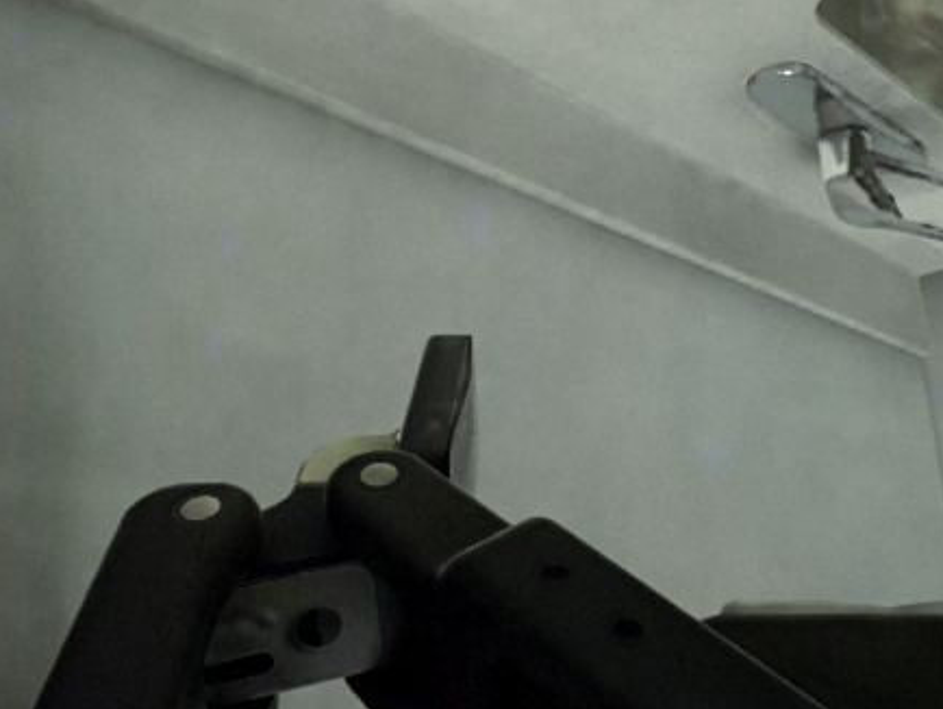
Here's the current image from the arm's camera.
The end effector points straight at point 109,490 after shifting 252mm to the left and 224mm down.
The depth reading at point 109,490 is 527mm.
